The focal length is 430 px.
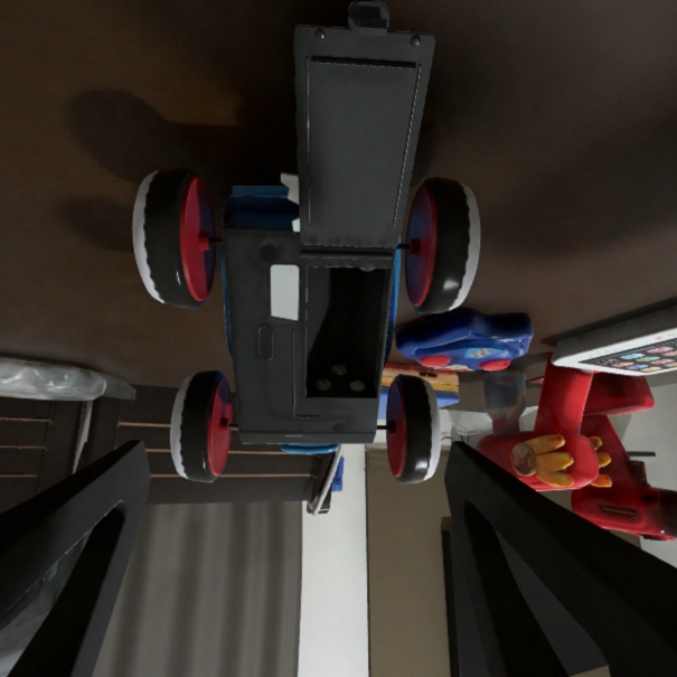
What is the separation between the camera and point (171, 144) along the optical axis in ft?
0.524

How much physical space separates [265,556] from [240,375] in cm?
133.1

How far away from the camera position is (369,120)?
0.370ft

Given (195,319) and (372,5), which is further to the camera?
(195,319)

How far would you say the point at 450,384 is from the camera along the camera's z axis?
48.3cm

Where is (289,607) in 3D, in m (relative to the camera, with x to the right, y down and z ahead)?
(-0.147, 0.800, 1.273)

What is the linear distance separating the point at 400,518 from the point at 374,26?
175.7 centimetres

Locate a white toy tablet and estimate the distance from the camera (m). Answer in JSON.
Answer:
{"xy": [654, 335], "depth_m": 0.309}

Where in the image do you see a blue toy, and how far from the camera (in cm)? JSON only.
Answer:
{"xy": [453, 349], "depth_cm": 33.0}

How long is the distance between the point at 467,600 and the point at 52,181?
6.195ft

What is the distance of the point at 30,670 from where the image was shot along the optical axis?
79 millimetres

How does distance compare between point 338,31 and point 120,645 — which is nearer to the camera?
point 338,31

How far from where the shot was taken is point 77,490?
0.260ft

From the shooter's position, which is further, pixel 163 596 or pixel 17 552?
pixel 163 596

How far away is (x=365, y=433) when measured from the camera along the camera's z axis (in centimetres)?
18.1

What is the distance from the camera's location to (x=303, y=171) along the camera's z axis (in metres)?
0.123

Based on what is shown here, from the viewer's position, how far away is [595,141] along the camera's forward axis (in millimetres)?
158

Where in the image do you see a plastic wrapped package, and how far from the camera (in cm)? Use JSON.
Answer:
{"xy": [21, 381], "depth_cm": 43.6}

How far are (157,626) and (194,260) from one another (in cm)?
133.0

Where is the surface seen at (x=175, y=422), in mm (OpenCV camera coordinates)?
(-65, 33, 169)

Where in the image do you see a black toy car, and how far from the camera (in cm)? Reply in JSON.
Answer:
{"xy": [356, 110], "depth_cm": 11.1}
